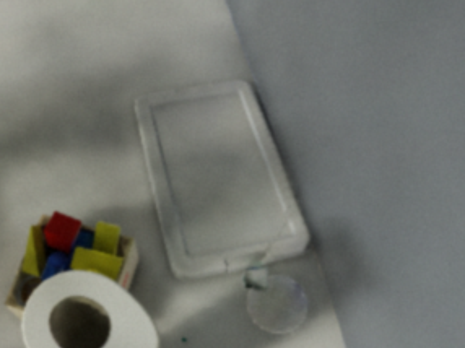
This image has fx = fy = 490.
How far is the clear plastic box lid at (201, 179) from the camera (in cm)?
74.6
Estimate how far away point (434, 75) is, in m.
0.347
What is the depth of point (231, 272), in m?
0.670
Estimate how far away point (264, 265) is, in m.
0.680
